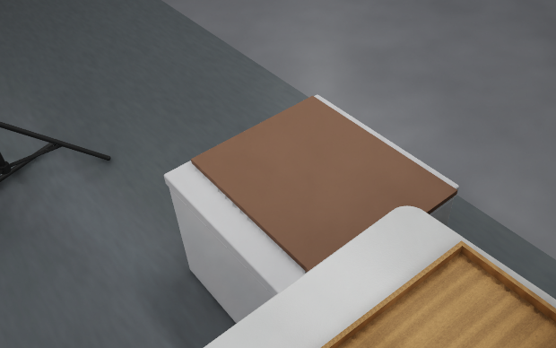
Looking through the camera, the wooden tray wall at (503, 276) is about 0.86 m away.
The depth of the white box at (249, 262) is 1.36 m.
The brown board at (275, 170) is at a depth of 1.57 m.
The distance from the camera to the spot at pixel (247, 141) is 1.67 m.
When the spot at pixel (4, 298) and the spot at pixel (396, 110) are compared by distance to the camera, the closer is the spot at pixel (4, 298).
Taking the spot at pixel (324, 215) as the reference, the spot at pixel (179, 250) is farther away by 0.54 m.
The camera is separated from the spot at pixel (499, 334) by 0.81 m.
